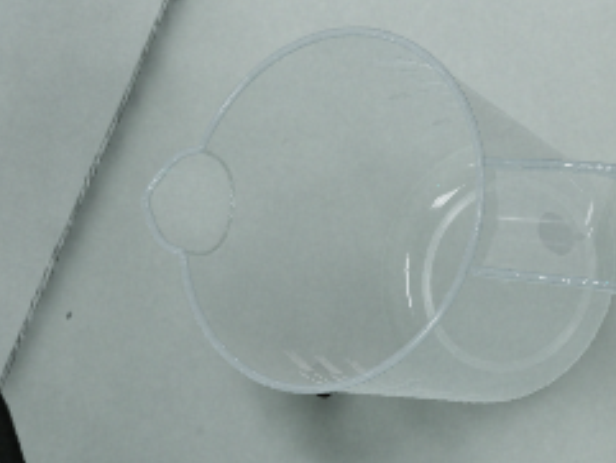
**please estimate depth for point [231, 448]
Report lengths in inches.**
Estimated at 18.9 in.

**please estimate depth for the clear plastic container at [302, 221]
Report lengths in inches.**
Estimated at 16.8 in.

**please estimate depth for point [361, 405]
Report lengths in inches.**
Estimated at 18.1 in.

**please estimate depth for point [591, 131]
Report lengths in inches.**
Estimated at 17.1 in.

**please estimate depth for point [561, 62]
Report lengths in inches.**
Estimated at 17.5 in.

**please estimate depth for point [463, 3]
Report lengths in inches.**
Estimated at 18.3 in.

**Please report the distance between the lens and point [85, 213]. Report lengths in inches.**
20.9 in or so.

